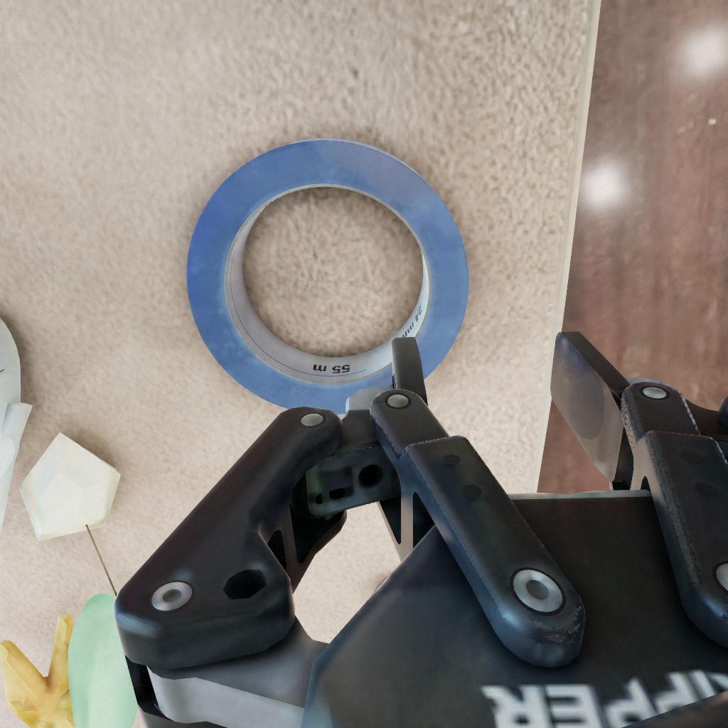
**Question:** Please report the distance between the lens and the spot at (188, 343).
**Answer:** 10.1 in

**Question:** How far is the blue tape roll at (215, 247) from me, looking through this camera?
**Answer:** 8.3 in

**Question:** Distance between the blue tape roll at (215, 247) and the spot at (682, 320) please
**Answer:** 8.3 in

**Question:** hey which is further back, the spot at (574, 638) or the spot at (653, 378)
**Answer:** The spot at (653, 378)

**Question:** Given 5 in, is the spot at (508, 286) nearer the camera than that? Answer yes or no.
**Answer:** No

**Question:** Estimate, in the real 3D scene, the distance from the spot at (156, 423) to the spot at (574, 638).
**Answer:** 9.6 in

